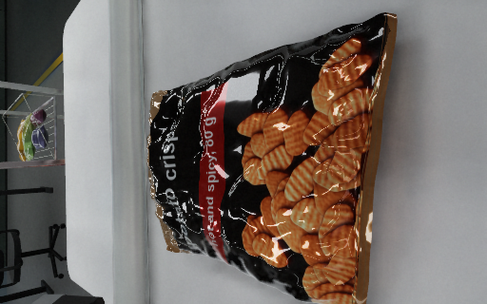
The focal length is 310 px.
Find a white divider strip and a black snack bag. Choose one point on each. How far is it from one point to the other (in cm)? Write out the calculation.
White divider strip: pixel (123, 184), depth ≈ 41.1 cm
Black snack bag: pixel (295, 154), depth ≈ 18.2 cm
Offset across the image ≈ 19.3 cm
Depth offset = 41.1 - 18.2 = 22.9 cm
Total distance = √(offset across the image² + depth offset²) = √(19.3² + 22.9²) = 29.9 cm
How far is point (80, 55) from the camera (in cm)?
66.0
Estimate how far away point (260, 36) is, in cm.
27.1
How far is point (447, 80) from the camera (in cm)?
16.8
